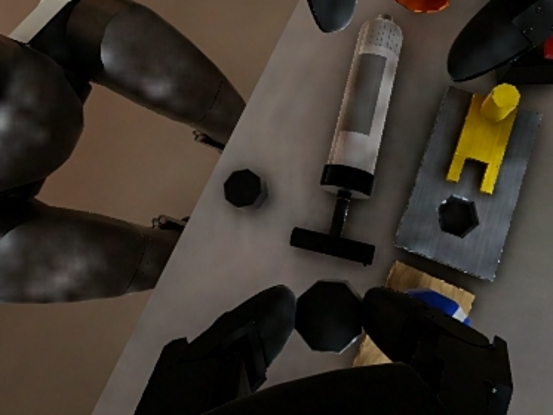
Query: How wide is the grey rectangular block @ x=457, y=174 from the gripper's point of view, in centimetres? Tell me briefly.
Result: 7.1 centimeters, roughly.
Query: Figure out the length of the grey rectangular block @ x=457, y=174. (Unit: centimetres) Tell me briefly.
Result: Maybe 12.8 centimeters.
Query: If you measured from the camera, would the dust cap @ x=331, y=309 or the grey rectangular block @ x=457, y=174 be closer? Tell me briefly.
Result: The dust cap is in front.
